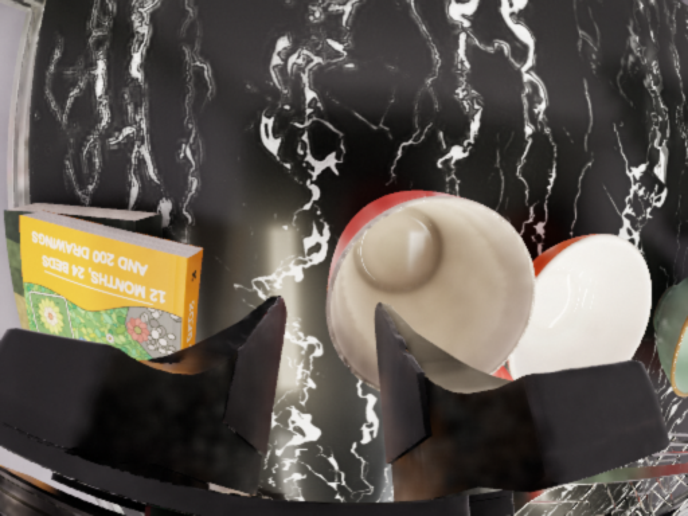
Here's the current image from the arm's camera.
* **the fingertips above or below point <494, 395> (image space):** Above
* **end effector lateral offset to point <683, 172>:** 0.308 m to the right
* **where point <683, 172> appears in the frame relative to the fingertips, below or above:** Above
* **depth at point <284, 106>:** 0.204 m
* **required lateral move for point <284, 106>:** Left
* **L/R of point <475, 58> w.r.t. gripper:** Right
